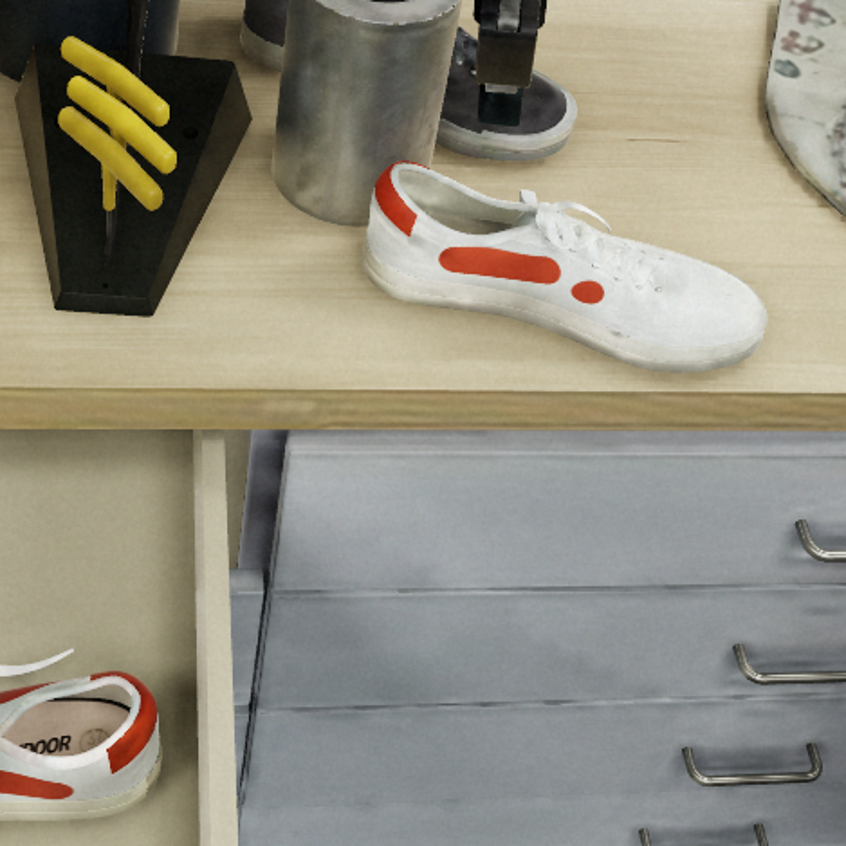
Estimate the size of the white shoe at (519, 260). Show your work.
Real size ~ 23.9 cm
Endpoints: (369, 217), (764, 330)
Size in the image = sqrt((764 - 369)**2 + (330 - 217)**2) = 411 px
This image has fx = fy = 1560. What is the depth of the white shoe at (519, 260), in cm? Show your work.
Depth = focal length * real size / size in the image = 1560 * 23.9 / 411 = 90.7 cm
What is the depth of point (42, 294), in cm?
88.9
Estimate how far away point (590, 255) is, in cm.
88.0
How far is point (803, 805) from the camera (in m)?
1.30
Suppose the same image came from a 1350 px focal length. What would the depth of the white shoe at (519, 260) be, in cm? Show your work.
Depth = focal length * real size / size in the image = 1350 * 23.9 / 411 = 78.5 cm
